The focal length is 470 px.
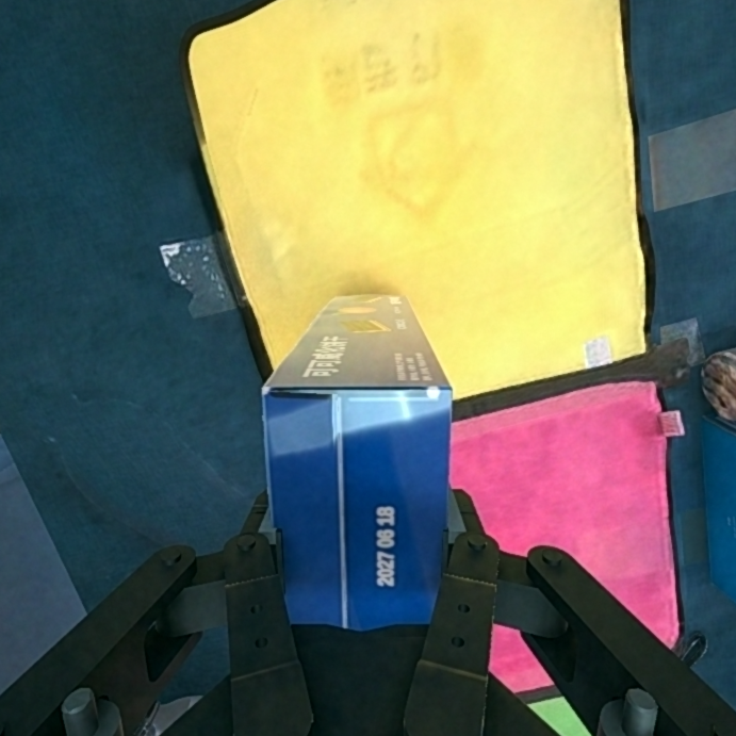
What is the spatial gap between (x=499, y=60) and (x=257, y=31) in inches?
6.31

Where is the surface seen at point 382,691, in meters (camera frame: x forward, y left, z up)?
(0.088, -0.003, -0.060)

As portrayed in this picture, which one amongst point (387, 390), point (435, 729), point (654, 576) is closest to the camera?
point (435, 729)

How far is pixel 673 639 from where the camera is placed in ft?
1.433

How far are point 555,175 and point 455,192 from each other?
7.1cm

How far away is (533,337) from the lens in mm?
361

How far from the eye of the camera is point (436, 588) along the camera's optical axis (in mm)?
142

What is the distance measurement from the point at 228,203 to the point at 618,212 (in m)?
0.279

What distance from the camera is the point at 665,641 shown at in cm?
43.7

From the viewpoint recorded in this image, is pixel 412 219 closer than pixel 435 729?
No

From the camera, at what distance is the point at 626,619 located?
0.103 m

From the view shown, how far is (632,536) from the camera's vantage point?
0.408 meters

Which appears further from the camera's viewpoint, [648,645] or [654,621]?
[654,621]

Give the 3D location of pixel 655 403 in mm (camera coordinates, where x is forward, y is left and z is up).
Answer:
(377, -230, -28)

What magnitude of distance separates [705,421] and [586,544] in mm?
141

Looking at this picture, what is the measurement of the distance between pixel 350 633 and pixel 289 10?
0.354 meters

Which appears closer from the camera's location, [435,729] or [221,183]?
[435,729]

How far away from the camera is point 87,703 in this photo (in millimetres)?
85

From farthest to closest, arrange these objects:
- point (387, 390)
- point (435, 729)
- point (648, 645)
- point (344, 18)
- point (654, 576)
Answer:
point (654, 576) > point (344, 18) > point (387, 390) > point (648, 645) > point (435, 729)

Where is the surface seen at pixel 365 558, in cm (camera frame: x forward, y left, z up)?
(13.9, 0.1, -5.6)

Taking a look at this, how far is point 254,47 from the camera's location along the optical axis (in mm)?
308

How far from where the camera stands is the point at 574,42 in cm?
31.1

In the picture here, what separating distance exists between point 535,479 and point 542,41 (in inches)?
12.63
